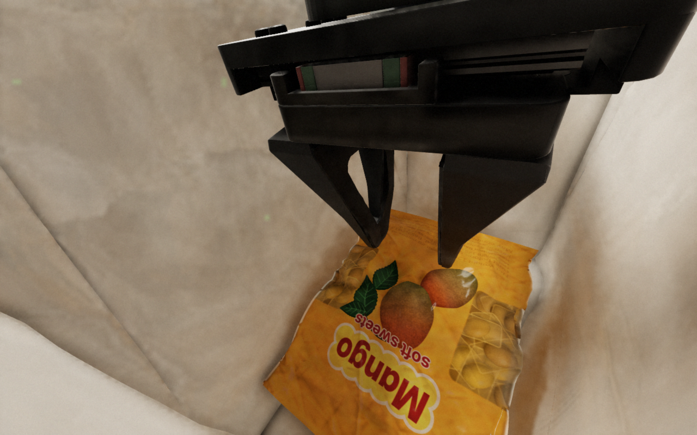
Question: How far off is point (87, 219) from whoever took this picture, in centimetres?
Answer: 9.1

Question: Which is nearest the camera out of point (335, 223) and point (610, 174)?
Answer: point (610, 174)

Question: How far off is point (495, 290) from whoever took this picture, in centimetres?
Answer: 16.3

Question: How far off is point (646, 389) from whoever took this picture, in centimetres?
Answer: 7.5

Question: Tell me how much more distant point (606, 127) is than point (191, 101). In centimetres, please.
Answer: 3.2

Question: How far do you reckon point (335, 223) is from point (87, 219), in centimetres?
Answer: 17.6

